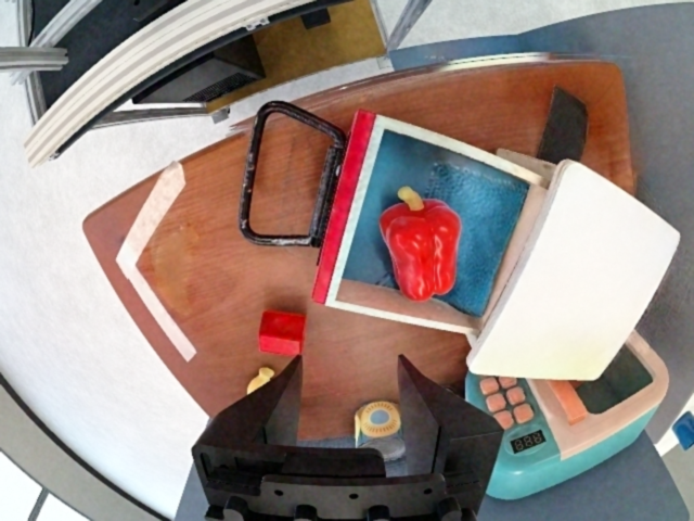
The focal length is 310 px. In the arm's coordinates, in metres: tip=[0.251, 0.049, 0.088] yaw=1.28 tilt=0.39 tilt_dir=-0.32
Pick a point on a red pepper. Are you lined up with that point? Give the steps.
Red pepper: at (429, 242)
Going straight down, the gripper lands at: (350, 266)
Error right in the picture ≈ 0.044 m
Error up in the picture ≈ 0.059 m
Picture right, in the arm's axes = (cos(yaw), sin(yaw)) = (cos(1.28), sin(1.28)) = (0.287, 0.958)
Picture up, in the arm's axes = (-sin(yaw), cos(yaw)) = (-0.958, 0.287)
Move = error right × picture right + error up × picture up = 0.044 × (0.287, 0.958) + 0.059 × (-0.958, 0.287) = (-0.044, 0.059) m
Goal = tip + move = (0.251, 0.049) + (-0.044, 0.059) = (0.207, 0.108) m
Length of the move = √((-0.044)² + 0.059²) = 0.074 m
Lined up (within 0.02 m)? 0.074 ≥ 0.02, so no
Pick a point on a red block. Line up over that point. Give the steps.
Red block: at (278, 335)
Going straight down, the gripper lands at: (350, 266)
Error right in the picture ≈ -0.062 m
Error up in the picture ≈ -0.048 m
Picture right, in the arm's axes = (cos(yaw), sin(yaw)) = (cos(1.28), sin(1.28)) = (0.287, 0.958)
Picture up, in the arm's axes = (-sin(yaw), cos(yaw)) = (-0.958, 0.287)
Move = error right × picture right + error up × picture up = -0.062 × (0.287, 0.958) + (-0.048) × (-0.958, 0.287) = (0.028, -0.073) m
Goal = tip + move = (0.251, 0.049) + (0.028, -0.073) = (0.279, -0.024) m
Length of the move = √(0.028² + (-0.073)²) = 0.078 m
Lined up before moving (within 0.02 m)? 0.078 ≥ 0.02, so no
